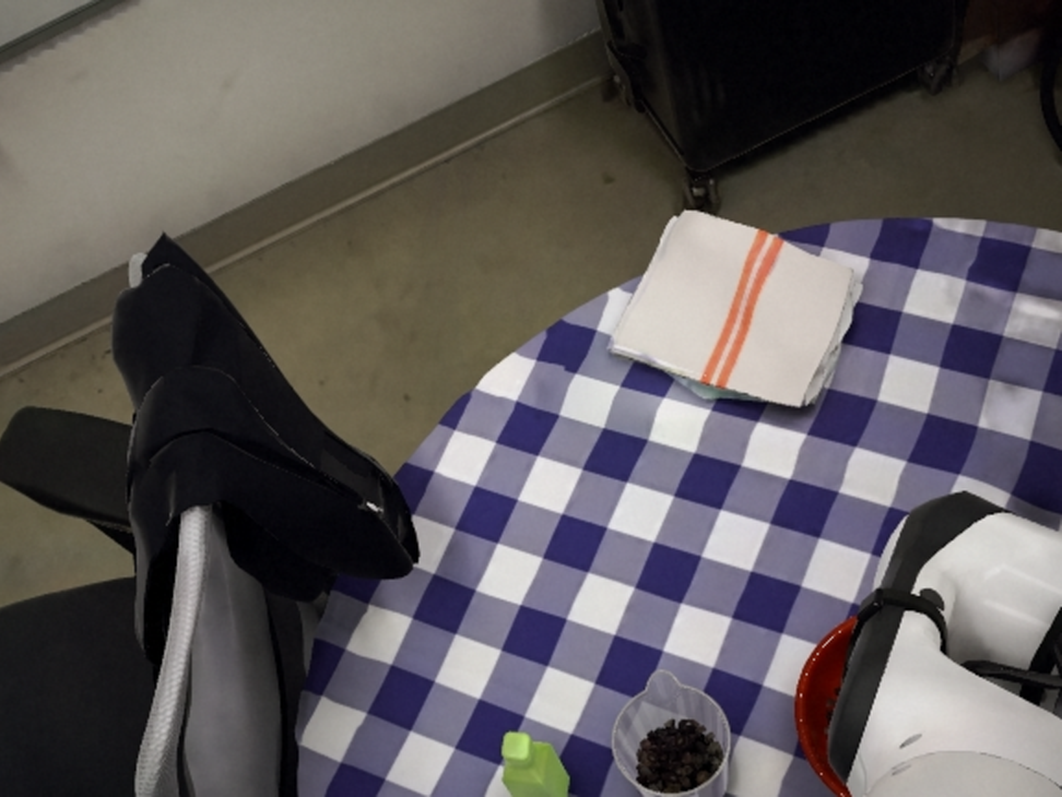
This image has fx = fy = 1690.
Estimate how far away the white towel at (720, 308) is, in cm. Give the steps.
Physical span: about 18.2 cm
Opposite edges: (643, 276), (838, 359)
Span in the image = sqrt((838 - 643)^2 + (359 - 276)^2) = 212 px
Distance = focal length * physical span / span in the image = 1690 * 18.2 / 212 = 145.1 cm
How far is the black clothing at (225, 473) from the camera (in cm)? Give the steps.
Physical span: about 25.2 cm
Opposite edges: (139, 284), (281, 595)
Span in the image = sqrt((281 - 139)^2 + (595 - 284)^2) = 342 px
Distance = focal length * physical span / span in the image = 1690 * 25.2 / 342 = 124.5 cm
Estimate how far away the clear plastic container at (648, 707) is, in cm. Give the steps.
Physical span: about 8.2 cm
Opposite edges: (612, 733), (729, 733)
Span in the image = 729 - 612 = 117 px
Distance = focal length * physical span / span in the image = 1690 * 8.2 / 117 = 118.4 cm
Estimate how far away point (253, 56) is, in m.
2.33
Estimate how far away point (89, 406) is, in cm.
256.9
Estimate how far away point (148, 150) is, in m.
2.39
